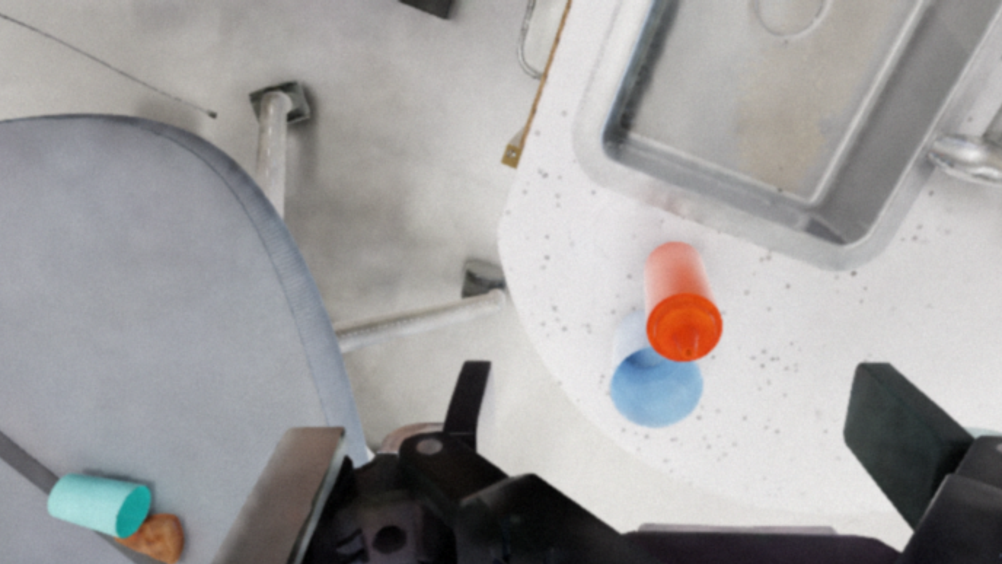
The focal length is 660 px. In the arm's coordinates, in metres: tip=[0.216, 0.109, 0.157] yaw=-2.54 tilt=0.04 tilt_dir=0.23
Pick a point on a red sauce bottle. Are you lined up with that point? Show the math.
Red sauce bottle: pixel (680, 335)
Where the gripper would land: (619, 200)
Error right in the picture ≈ 0.024 m
Error up in the picture ≈ -0.039 m
Picture right, in the arm's axes = (cos(yaw), sin(yaw)) = (cos(-2.54), sin(-2.54)) = (-0.824, -0.566)
Picture up, in the arm's axes = (-sin(yaw), cos(yaw)) = (0.566, -0.824)
Move = error right · picture right + error up · picture up = 0.024 · (-0.824, -0.566) + (-0.039) · (0.566, -0.824) = (-0.042, 0.019) m
Target = tip + move = (0.216, 0.109) + (-0.042, 0.019) = (0.174, 0.128) m
Distance to move = √((-0.042)² + 0.019²) = 0.046 m
Lined up (within 0.02 m)? 0.046 ≥ 0.02, so no
